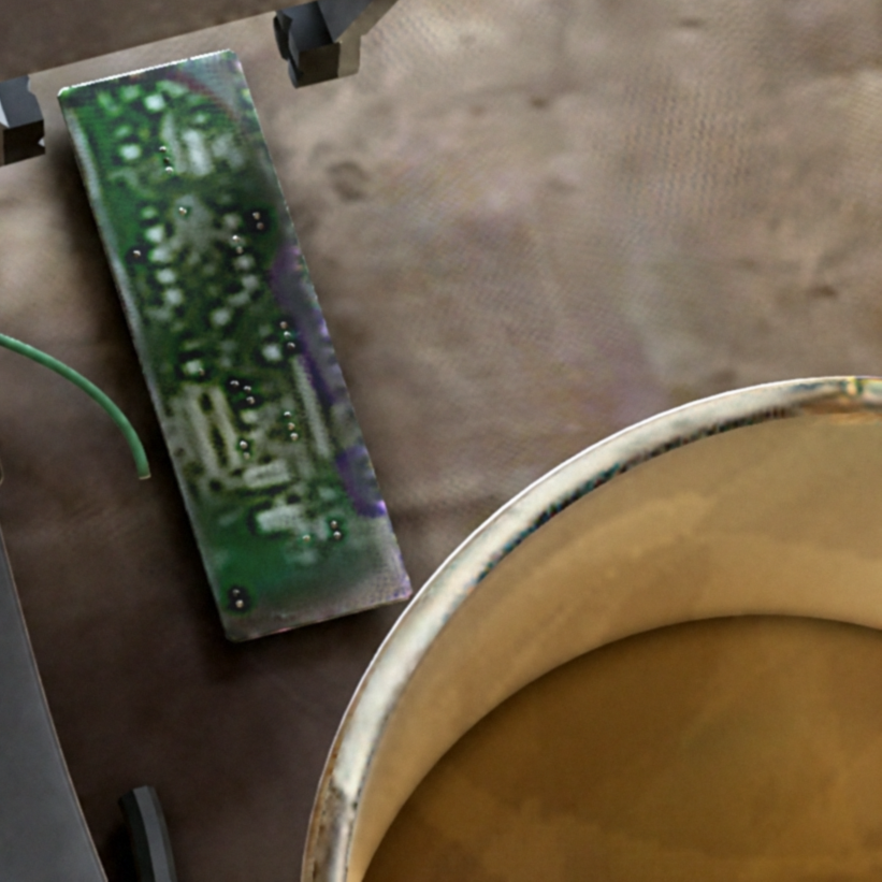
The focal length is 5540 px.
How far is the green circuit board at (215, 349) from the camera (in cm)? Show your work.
Real span: about 4.2 cm
Edge pixels: (144, 372), (323, 316)
Span in pixels = sqrt((323 - 144)^2 + (372 - 316)^2) = 188 px
Depth = focal length * real span / span in pixels = 5540 * 4.2 / 188 = 123.8 cm
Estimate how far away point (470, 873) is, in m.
1.11
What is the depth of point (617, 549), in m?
1.07
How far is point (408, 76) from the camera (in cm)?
126.3
